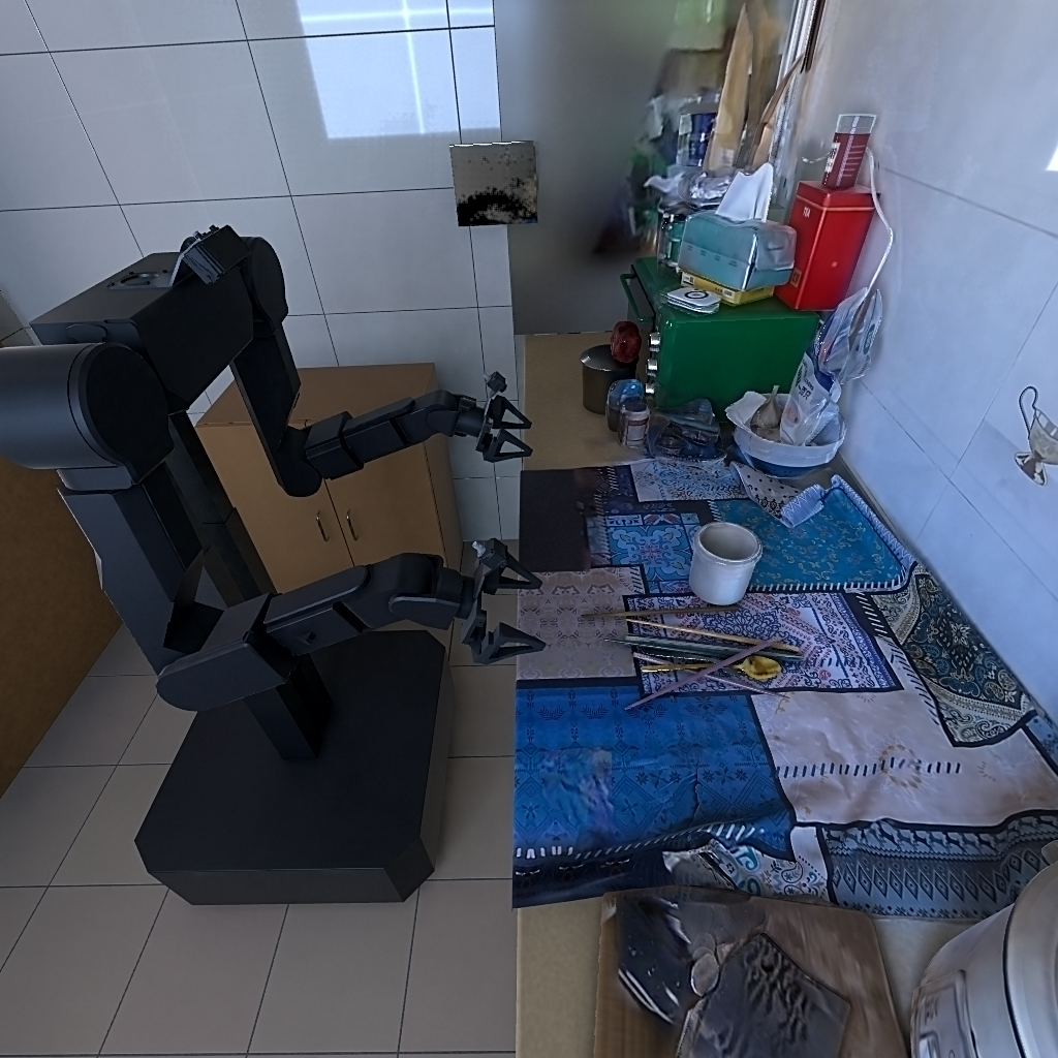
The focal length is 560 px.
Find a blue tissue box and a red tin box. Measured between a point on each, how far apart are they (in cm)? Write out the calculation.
Blue tissue box: at (729, 255), depth ~ 105.7 cm
Red tin box: at (830, 273), depth ~ 102.2 cm
Gap across the image ~ 17.6 cm
Depth gap = 105.7 - 102.2 = 3.5 cm
Straight-line distance = sqrt(gap across the image**2 + depth gap**2) = sqrt(17.6**2 + 3.5**2) = 17.9 cm
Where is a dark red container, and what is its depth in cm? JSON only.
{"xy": [841, 155], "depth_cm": 95.3}
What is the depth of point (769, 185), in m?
1.00
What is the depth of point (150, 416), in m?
0.59
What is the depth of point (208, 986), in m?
1.19
